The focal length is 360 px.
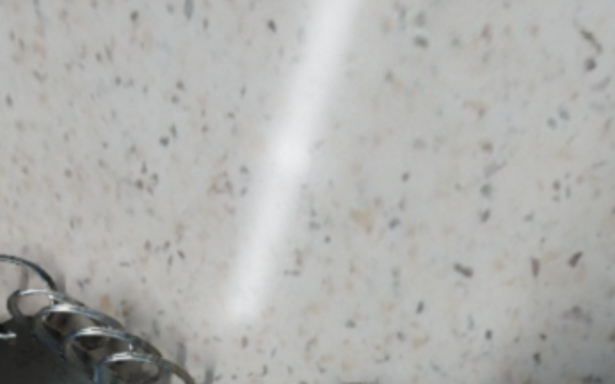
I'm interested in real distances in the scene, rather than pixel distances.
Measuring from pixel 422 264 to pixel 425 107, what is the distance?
0.105 ft

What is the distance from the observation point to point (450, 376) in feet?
0.23

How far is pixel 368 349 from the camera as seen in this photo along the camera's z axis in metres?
0.08

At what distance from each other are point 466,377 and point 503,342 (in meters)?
0.01

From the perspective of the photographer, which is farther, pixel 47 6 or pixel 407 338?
pixel 47 6

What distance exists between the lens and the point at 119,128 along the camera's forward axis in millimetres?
105

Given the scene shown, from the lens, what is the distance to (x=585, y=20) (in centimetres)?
6.0

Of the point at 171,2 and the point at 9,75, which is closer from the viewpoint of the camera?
the point at 171,2

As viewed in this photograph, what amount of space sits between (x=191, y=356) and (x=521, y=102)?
0.10m

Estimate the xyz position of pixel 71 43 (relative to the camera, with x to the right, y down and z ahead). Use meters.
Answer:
(-0.051, -0.032, 0.110)

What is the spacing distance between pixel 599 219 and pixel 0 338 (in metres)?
0.15

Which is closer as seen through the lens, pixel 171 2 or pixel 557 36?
pixel 557 36

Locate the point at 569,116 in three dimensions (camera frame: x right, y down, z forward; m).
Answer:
(0.050, -0.014, 0.060)

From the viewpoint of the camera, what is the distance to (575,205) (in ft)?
0.20

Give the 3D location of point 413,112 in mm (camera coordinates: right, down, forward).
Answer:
(23, -16, 74)

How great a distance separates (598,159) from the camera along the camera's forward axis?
58 mm

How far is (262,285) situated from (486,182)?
5.7 centimetres

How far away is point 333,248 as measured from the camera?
0.08 metres

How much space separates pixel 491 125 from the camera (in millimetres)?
67

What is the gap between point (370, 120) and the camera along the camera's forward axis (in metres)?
0.08

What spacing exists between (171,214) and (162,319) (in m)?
0.03

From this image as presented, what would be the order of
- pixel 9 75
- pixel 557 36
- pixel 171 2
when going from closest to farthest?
pixel 557 36
pixel 171 2
pixel 9 75

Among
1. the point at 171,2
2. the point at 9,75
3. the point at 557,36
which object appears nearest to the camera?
the point at 557,36
